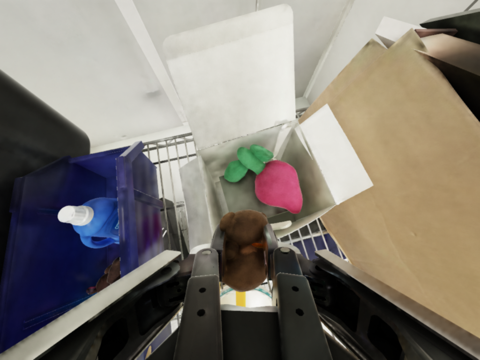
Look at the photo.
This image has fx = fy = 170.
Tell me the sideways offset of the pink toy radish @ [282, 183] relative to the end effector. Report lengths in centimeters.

right: 5.0 cm

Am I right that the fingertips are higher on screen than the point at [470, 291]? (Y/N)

Y

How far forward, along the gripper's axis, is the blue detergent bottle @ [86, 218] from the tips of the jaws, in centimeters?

7.3 cm

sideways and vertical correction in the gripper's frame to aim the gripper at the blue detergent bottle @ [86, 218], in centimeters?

left: 19.1 cm, down: 1.5 cm

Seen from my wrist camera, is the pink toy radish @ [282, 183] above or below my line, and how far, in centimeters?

up: 2.6 cm

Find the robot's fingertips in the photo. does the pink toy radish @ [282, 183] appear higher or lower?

higher

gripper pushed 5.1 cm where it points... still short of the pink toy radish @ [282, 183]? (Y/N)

Y

